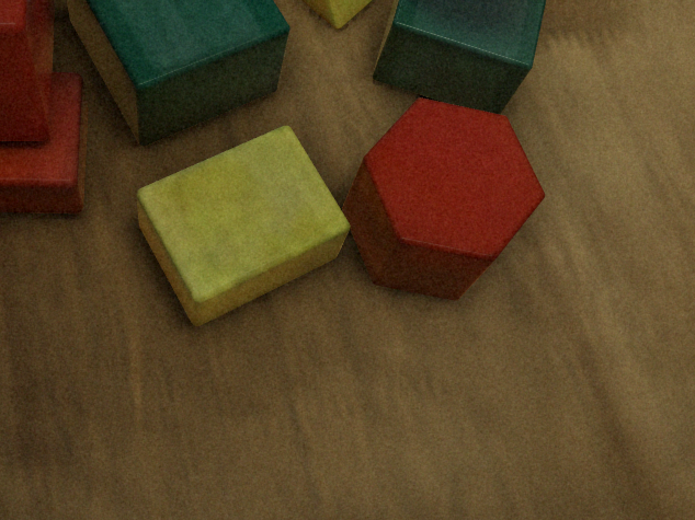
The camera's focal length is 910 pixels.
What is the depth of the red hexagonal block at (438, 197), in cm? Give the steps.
True size ≈ 4.6 cm
Edges: (369, 274), (508, 120)
Size in pixels = sqrt((508 - 369)^2 + (274 - 120)^2) = 207 px
Distance from the camera = focal length * true size / size in pixels = 910 * 4.6 / 207 = 20.2 cm
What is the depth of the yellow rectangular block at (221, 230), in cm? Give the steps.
True size ≈ 4.0 cm
Edges: (159, 262), (323, 180)
Size in pixels = sqrt((323 - 159)^2 + (262 - 180)^2) = 183 px
Distance from the camera = focal length * true size / size in pixels = 910 * 4.0 / 183 = 19.9 cm
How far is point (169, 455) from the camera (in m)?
0.192
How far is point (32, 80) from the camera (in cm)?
17.3
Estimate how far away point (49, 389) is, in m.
0.193
